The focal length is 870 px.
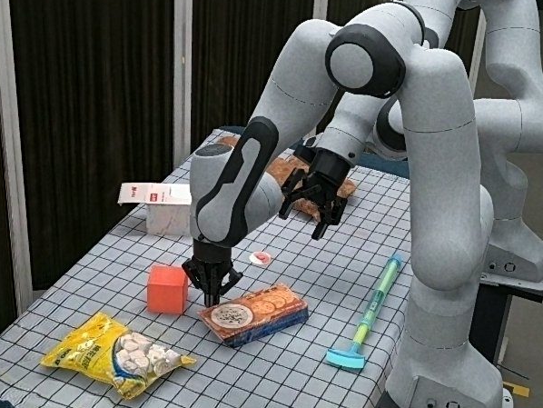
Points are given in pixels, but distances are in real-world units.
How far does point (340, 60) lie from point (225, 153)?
38.1 cm

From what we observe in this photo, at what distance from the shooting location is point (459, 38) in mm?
2688

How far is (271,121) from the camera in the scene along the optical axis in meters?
1.40

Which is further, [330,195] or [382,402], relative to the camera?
[330,195]

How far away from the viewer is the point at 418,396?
1.50 m

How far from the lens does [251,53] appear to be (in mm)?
2583

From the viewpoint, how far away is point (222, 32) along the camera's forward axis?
2.48 meters

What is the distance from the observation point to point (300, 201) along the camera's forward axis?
2102 millimetres

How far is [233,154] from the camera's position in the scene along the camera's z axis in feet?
4.71

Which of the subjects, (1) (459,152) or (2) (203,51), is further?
(2) (203,51)

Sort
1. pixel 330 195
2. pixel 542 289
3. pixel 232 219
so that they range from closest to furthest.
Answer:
pixel 232 219
pixel 330 195
pixel 542 289

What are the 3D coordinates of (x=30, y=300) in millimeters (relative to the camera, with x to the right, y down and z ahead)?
(-580, 231, 2104)

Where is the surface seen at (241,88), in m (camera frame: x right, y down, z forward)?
(-0.088, -0.346, 2.617)

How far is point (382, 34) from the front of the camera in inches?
49.26

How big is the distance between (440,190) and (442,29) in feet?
1.80

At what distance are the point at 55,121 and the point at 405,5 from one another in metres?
1.35

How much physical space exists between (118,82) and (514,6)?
3.670 feet
